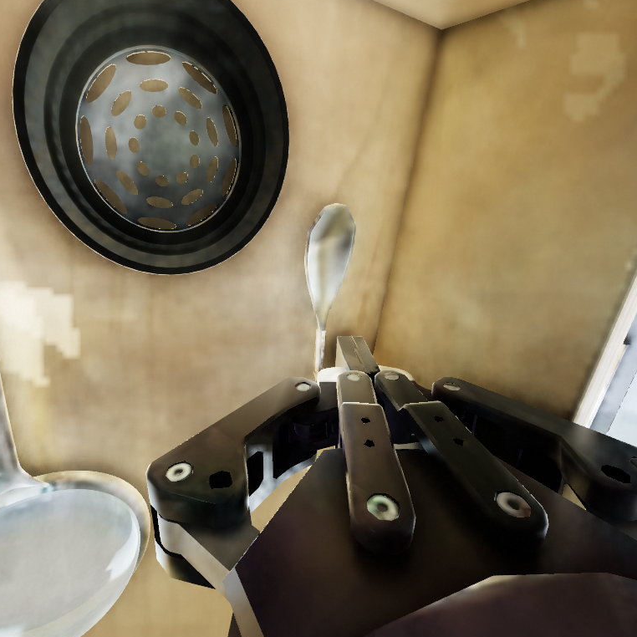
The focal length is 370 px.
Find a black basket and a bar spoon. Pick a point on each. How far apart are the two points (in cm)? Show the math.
Black basket: at (80, 48), depth: about 8.5 cm
Bar spoon: at (338, 229), depth: about 14.4 cm
Offset in the image plane: about 7.5 cm
Depth offset = 14.4 - 8.5 = 5.9 cm
Total distance = sqrt(offset in the image plane^2 + depth offset^2) = sqrt(7.5^2 + 5.9^2) = 9.5 cm
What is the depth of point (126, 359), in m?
0.127
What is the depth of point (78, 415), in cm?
12.6
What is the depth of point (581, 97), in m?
0.102
